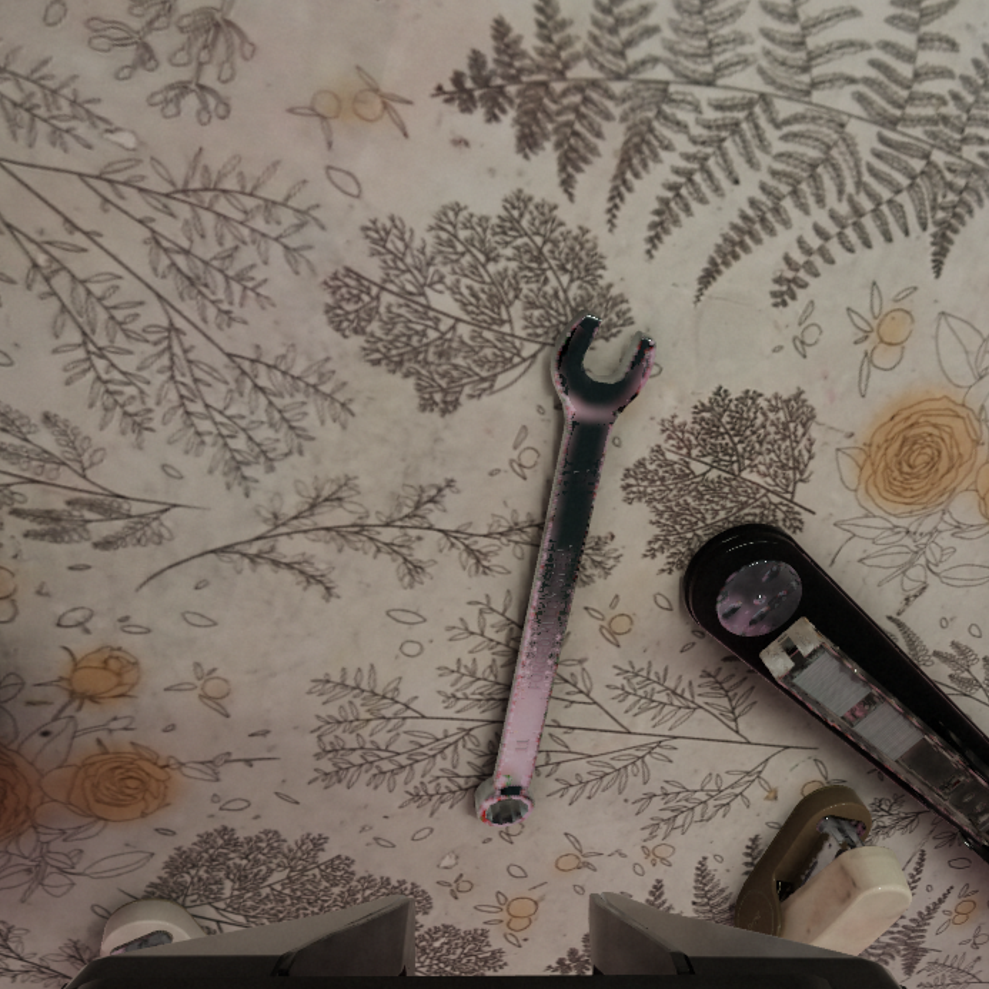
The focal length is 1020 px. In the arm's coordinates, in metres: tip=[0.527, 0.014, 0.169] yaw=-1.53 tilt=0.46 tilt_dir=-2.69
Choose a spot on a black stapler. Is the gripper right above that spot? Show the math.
Black stapler: pixel (788, 607)
Where the gripper would land: (416, 532)
Gap right in the image ≈ 0.108 m
Gap up in the image ≈ -0.032 m
Image right, in the arm's axes = (cos(yaw), sin(yaw)) = (cos(-1.53), sin(-1.53)) = (0.041, -0.999)
Image up, in the arm's axes = (-sin(yaw), cos(yaw)) = (0.999, 0.041)
Move = gap right × image right + gap up × image up = 0.108 × (0.041, -0.999) + (-0.032) × (0.999, 0.041) = (-0.028, -0.109) m
Target = tip + move = (0.527, 0.014) + (-0.028, -0.109) = (0.499, -0.095) m
Distance to move = √((-0.028)² + (-0.109)²) = 0.113 m
Lined up (within 0.02 m)? 0.113 ≥ 0.02, so no
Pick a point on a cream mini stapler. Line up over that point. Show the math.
Cream mini stapler: pixel (818, 886)
Where the gripper would land: (416, 532)
Gap right in the image ≈ 0.125 m
Gap up in the image ≈ -0.135 m
Image right, in the arm's axes = (cos(yaw), sin(yaw)) = (cos(-1.53), sin(-1.53)) = (0.041, -0.999)
Image up, in the arm's axes = (-sin(yaw), cos(yaw)) = (0.999, 0.041)
Move = gap right × image right + gap up × image up = 0.125 × (0.041, -0.999) + (-0.135) × (0.999, 0.041) = (-0.130, -0.130) m
Target = tip + move = (0.527, 0.014) + (-0.130, -0.130) = (0.397, -0.116) m
Distance to move = √((-0.130)² + (-0.130)²) = 0.184 m
Lined up already (within 0.02 m)? 0.184 ≥ 0.02, so no
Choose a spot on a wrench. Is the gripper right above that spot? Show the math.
Wrench: pixel (590, 406)
Where the gripper would land: (416, 532)
Gap right in the image ≈ 0.046 m
Gap up in the image ≈ 0.037 m
Image right, in the arm's axes = (cos(yaw), sin(yaw)) = (cos(-1.53), sin(-1.53)) = (0.041, -0.999)
Image up, in the arm's axes = (-sin(yaw), cos(yaw)) = (0.999, 0.041)
Move = gap right × image right + gap up × image up = 0.046 × (0.041, -0.999) + 0.037 × (0.999, 0.041) = (0.039, -0.044) m
Target = tip + move = (0.527, 0.014) + (0.039, -0.044) = (0.566, -0.030) m
Distance to move = √(0.039² + (-0.044)²) = 0.059 m
Lined up (within 0.02 m)? 0.059 ≥ 0.02, so no
